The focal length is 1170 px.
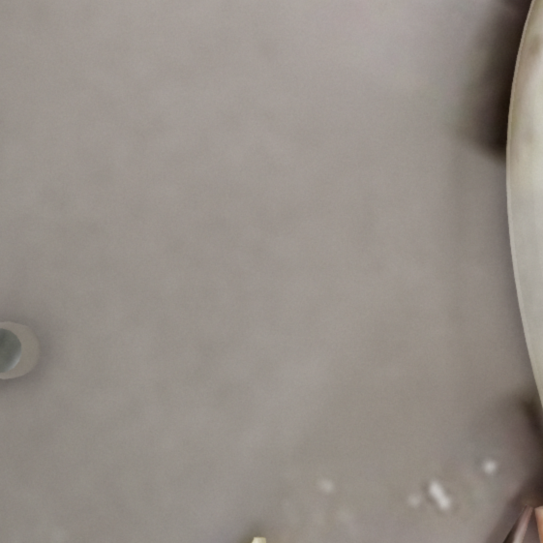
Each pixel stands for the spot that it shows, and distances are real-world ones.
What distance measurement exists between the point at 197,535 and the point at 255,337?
0.083 feet

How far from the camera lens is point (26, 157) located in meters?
0.150

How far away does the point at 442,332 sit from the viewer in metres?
0.146

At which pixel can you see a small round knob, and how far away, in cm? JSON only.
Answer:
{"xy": [2, 342], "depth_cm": 13.9}

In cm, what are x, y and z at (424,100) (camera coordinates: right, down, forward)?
(1.9, -2.2, 14.8)

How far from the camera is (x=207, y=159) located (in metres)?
0.149

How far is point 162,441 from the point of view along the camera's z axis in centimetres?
14.7

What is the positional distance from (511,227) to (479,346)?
0.017 m

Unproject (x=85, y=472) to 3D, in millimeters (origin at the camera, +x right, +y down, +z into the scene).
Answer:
(-23, 25, 147)

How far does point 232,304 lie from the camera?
0.147m

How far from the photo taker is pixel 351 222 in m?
0.147

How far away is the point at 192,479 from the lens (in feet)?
0.480

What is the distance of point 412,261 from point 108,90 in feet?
0.144

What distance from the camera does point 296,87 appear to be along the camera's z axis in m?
0.148
